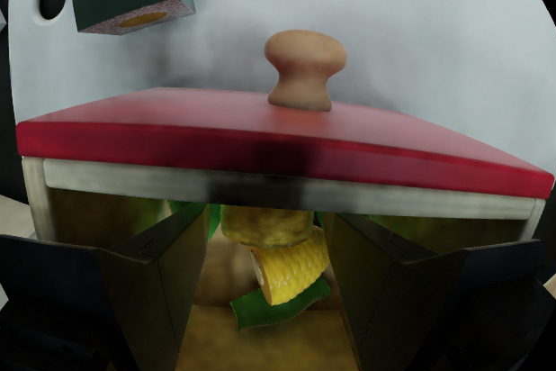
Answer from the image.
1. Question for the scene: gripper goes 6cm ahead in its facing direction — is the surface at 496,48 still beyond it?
Nope
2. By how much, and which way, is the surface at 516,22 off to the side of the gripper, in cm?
Right: 14.3cm
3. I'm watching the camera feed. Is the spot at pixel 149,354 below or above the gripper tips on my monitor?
Below
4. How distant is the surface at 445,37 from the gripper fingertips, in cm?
12.0cm
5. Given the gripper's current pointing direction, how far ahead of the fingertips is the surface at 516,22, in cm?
2.8cm
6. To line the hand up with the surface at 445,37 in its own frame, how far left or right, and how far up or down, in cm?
Right: 8.7cm / up: 7.7cm
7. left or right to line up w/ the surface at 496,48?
Right
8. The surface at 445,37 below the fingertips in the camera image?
Nope
